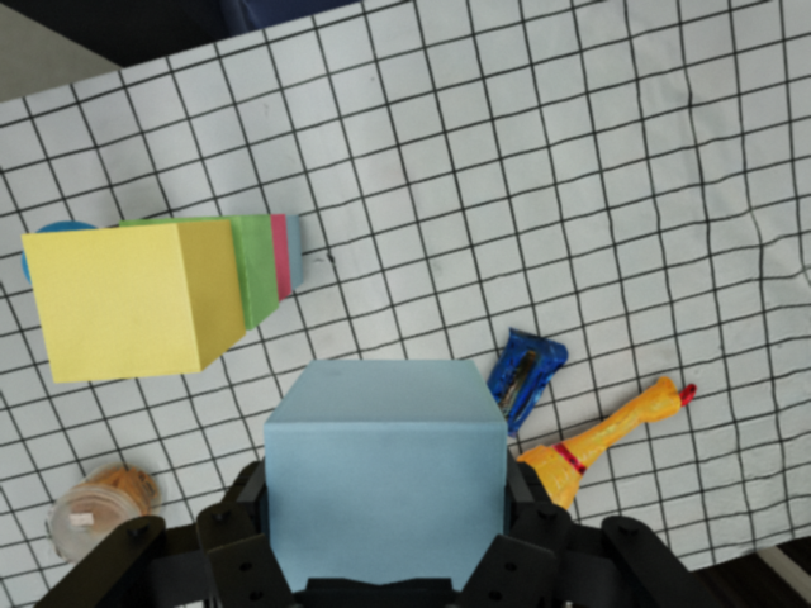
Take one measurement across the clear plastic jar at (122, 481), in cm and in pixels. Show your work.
Actual size ≈ 7.7 cm
Edges: (95, 469), (161, 500)
Apparent size = √((161 − 95)² + (500 − 469)²) = 73 px
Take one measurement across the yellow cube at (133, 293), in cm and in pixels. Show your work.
Actual size ≈ 7.0 cm
Edges: (129, 226), (140, 377)
Apparent size = √((140 − 129)² + (377 − 226)²) = 151 px
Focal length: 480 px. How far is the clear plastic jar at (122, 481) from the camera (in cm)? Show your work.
Depth = focal length × actual size ÷ apparent size = 480 × 7.7 ÷ 73 = 50.6 cm
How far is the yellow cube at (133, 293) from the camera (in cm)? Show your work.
Depth = focal length × actual size ÷ apparent size = 480 × 7.0 ÷ 151 = 22.3 cm
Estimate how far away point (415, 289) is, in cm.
50.2
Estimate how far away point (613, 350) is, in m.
0.519
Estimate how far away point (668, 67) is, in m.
0.465
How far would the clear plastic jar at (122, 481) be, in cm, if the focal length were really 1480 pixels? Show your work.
Depth = focal length × actual size ÷ apparent size = 1480 × 7.7 ÷ 73 = 156.1 cm
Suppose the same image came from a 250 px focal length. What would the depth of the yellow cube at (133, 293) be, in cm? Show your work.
Depth = focal length × actual size ÷ apparent size = 250 × 7.0 ÷ 151 = 11.6 cm
